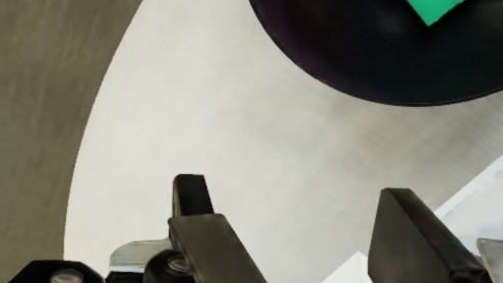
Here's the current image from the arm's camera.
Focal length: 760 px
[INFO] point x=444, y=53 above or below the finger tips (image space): Above
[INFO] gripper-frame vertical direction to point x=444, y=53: Down
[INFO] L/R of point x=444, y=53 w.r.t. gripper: Right
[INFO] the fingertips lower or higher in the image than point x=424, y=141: Lower
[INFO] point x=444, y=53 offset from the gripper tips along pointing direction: 22.1 centimeters
